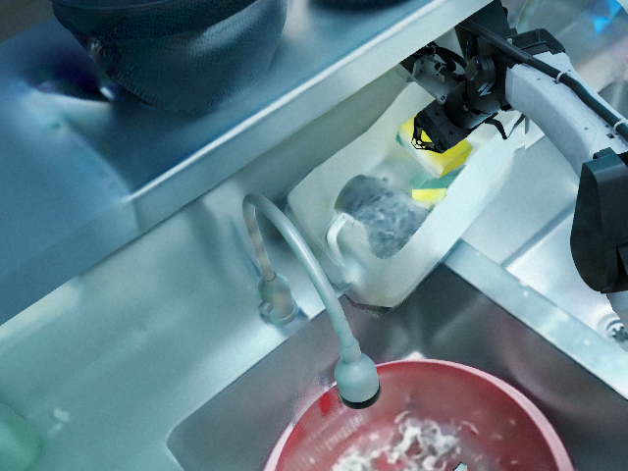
1. what is distance of the spot at pixel (382,453) to the camera
I need it in centimetres.
111.1
2. Between the tap at (277,291) and the spot at pixel (337,416), which is further from where the shot was taken?
spot at pixel (337,416)
3. For the log: distance between the grey scourer at (364,191) and the tap at (277,291), in centimetres?
18.4
4. How much distance separates the camera from the spot at pixel (454,111), in centimetres?
86.4
5. Depth ordering question: the grey scourer at (364,191) in front of the spot at pixel (323,456) relative to the camera? Return a boolean.
true
6. Range to the spot at pixel (475,459), in centimetres?
108.0
